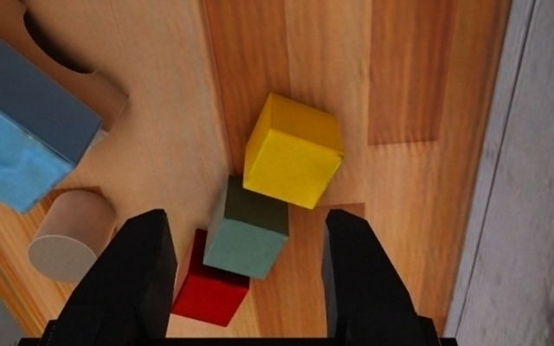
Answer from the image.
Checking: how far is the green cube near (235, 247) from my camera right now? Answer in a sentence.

The z-distance from the camera to the green cube near (235, 247) is 196 millimeters.

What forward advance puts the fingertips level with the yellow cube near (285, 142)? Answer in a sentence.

Measured along the approach axis, the fingertips are short of the yellow cube near (285, 142) by 37 millimeters.

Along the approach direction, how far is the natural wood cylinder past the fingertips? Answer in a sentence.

Along the gripper's pointing direction, the natural wood cylinder lies ahead of the fingertips by 35 millimeters.

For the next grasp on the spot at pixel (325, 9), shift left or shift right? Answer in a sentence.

To center on the spot at pixel (325, 9), the arm must translate right.

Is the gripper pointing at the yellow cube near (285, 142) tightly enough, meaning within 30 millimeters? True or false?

true

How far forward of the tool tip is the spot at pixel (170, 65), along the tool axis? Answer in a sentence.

To be level with the spot at pixel (170, 65), the gripper must still advance 66 millimeters.

